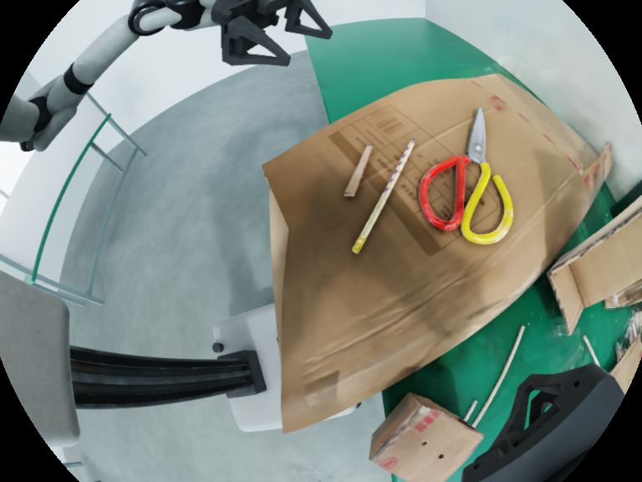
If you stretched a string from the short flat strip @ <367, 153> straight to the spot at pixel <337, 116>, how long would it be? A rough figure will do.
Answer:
about 18 cm
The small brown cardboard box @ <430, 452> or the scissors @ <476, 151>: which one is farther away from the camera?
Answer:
the scissors
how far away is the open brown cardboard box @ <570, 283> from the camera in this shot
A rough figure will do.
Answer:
about 18 cm
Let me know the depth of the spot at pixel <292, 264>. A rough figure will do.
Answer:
about 26 cm
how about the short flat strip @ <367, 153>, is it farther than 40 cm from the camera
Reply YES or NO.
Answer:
NO
